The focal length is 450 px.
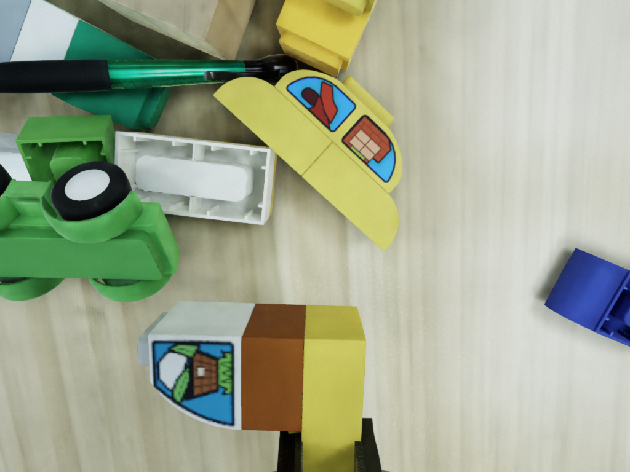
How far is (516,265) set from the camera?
0.744 feet

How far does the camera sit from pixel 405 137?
8.47 inches

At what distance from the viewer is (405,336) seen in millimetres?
236

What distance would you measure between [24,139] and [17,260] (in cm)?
5.2

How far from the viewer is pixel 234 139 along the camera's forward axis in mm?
217

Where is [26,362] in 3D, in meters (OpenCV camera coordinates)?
(-0.156, 0.068, 0.244)

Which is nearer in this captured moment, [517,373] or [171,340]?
[171,340]

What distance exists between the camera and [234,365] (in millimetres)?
140

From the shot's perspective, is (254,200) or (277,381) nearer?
(277,381)

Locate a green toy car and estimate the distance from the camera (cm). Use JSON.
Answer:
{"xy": [61, 231], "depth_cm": 16.7}

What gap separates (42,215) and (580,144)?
239 mm

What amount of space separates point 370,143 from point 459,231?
7.3 centimetres

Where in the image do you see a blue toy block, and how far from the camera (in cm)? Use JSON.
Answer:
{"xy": [595, 307], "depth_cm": 20.8}

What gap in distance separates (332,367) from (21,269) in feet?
0.471

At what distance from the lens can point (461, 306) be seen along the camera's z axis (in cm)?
23.2

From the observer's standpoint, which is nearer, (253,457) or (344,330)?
(344,330)

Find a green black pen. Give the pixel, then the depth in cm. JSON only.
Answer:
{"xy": [62, 82], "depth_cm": 17.0}

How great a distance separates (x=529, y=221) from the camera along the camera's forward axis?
222mm

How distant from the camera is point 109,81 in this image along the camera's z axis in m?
0.175

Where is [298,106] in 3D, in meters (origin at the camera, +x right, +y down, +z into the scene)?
(-0.007, -0.052, 0.182)
